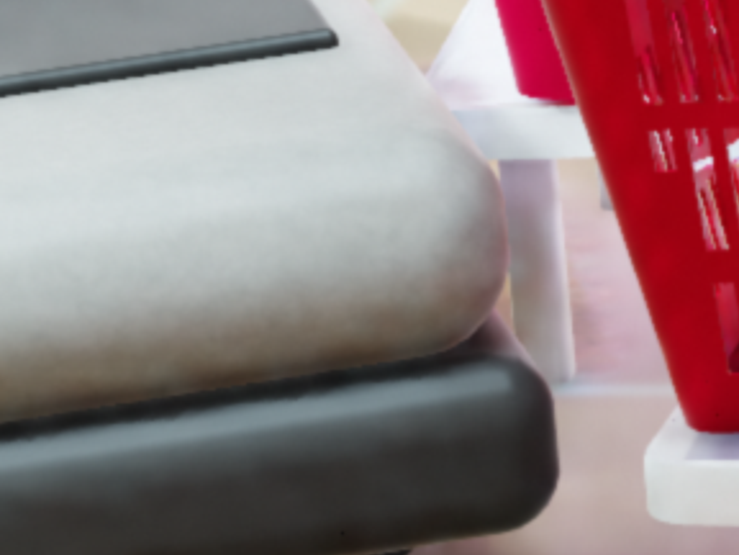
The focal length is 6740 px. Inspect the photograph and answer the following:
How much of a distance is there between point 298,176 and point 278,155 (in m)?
0.01

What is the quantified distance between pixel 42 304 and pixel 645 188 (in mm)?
253

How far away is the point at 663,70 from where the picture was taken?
2230 mm

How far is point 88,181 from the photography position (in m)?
2.41

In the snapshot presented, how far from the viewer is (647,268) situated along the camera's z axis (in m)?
2.27

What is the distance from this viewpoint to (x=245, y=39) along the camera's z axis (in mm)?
2527

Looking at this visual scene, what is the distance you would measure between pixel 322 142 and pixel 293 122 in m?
0.03

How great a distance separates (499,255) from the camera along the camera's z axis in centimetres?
243.7

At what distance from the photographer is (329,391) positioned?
2430 mm

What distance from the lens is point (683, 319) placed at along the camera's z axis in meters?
2.28

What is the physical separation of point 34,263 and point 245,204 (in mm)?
79

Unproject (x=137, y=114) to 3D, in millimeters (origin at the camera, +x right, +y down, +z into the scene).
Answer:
(-85, -60, 2474)

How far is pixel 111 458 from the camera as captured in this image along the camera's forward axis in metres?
2.41

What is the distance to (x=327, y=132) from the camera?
2.43 m

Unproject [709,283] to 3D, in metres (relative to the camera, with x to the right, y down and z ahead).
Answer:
(0.114, 0.002, 2.266)

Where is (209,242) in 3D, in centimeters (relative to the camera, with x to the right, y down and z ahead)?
(-5.7, -1.2, 240.1)
